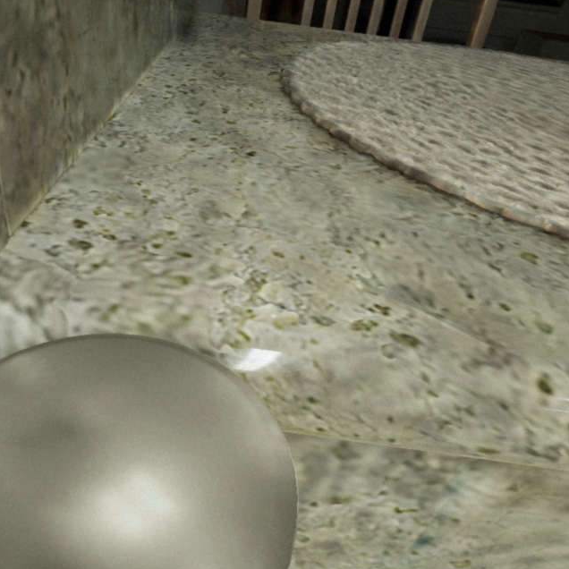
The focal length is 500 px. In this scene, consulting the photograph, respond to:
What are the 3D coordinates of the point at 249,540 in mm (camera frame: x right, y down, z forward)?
(-5, 37, 72)

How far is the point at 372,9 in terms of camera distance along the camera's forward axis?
1.019 meters

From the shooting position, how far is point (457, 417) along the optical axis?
0.134 m

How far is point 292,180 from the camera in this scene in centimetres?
20.9

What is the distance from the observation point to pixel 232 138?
0.778ft

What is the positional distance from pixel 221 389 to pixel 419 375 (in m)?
0.060

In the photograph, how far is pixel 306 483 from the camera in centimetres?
16.9

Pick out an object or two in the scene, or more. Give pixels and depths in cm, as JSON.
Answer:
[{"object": "round woven placemat", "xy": [549, 139], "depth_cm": 29.3}]

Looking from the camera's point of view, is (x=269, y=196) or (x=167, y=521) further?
(x=269, y=196)

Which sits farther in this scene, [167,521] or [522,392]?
[522,392]

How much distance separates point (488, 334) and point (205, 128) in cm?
16.2

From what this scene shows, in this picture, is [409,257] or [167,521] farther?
[409,257]

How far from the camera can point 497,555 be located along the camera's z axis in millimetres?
194

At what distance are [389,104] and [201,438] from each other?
268 mm

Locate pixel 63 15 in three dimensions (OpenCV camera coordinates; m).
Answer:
(-0.074, -0.090, 0.162)

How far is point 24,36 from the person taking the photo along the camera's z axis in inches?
5.34

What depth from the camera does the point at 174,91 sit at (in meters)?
0.282

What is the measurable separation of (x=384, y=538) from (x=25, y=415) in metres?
0.152
